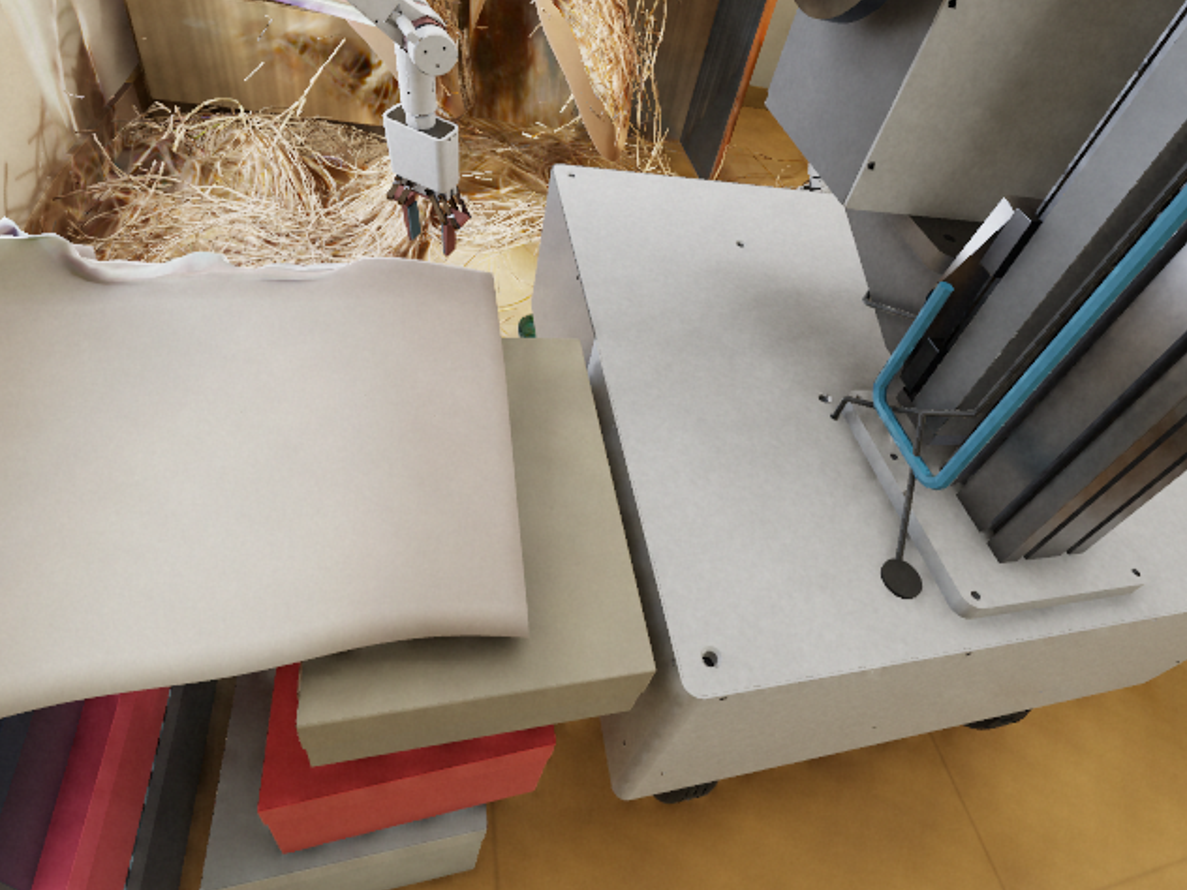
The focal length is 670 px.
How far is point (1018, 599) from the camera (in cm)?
44.0
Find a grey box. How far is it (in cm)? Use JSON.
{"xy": [365, 885], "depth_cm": 53.9}
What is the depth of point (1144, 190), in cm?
34.8
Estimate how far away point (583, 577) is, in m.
0.385
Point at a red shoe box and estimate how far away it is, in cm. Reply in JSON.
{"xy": [419, 804], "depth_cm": 46.9}
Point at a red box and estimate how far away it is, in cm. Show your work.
Pixel: (323, 757)
Opposite edges: (308, 758), (634, 702)
Size in the image = sqrt((634 - 308)^2 + (758 - 702)^2) = 331 px
Real size ≈ 16.8 cm
Distance from the camera = focal length * real size / size in the image = 670 * 16.8 / 331 = 34.0 cm
